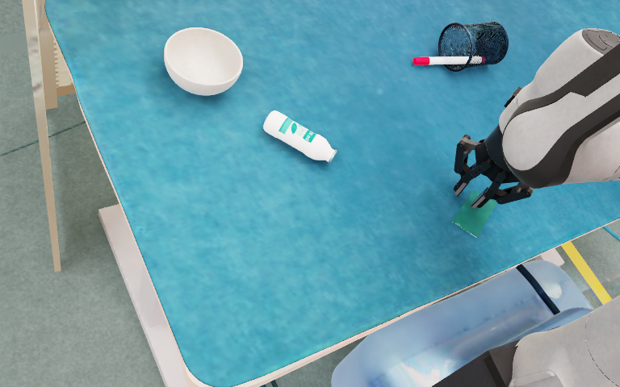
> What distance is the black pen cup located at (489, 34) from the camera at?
The depth of the black pen cup located at (489, 34) is 44.8 inches.
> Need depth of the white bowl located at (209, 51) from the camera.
From the viewpoint of this photo, the white bowl located at (209, 51) is 39.0 inches away.
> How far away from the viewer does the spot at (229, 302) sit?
Relative to the camera, the spot at (229, 302) sits at a depth of 31.4 inches.
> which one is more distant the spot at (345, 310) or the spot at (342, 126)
Between the spot at (342, 126) and the spot at (345, 310), the one that lies farther from the camera is the spot at (342, 126).
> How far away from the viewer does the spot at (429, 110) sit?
The camera is separated from the spot at (429, 110) by 43.3 inches.
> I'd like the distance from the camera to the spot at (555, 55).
The picture puts the spot at (555, 55) at a depth of 29.6 inches.
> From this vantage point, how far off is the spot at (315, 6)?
The camera's distance to the spot at (315, 6) comes out to 45.9 inches.
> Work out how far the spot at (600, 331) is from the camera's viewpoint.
Looking through the camera, the spot at (600, 331) is about 28.2 inches away.
